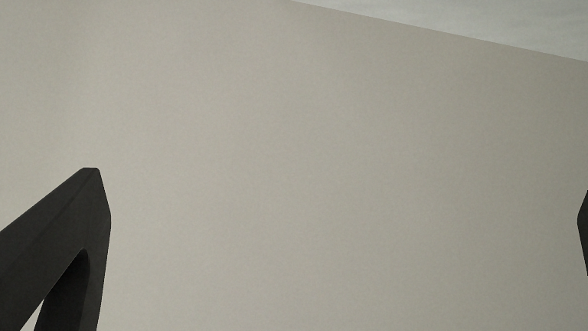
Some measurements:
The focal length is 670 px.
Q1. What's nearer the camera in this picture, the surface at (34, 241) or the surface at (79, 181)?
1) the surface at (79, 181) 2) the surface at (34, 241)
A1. 2

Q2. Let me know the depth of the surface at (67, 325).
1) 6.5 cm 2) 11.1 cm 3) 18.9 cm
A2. 2

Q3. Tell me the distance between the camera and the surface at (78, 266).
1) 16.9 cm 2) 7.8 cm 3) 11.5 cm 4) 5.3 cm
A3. 3

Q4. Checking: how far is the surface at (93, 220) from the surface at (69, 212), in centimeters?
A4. 1.3 cm.

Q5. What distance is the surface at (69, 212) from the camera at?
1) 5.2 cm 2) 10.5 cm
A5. 2

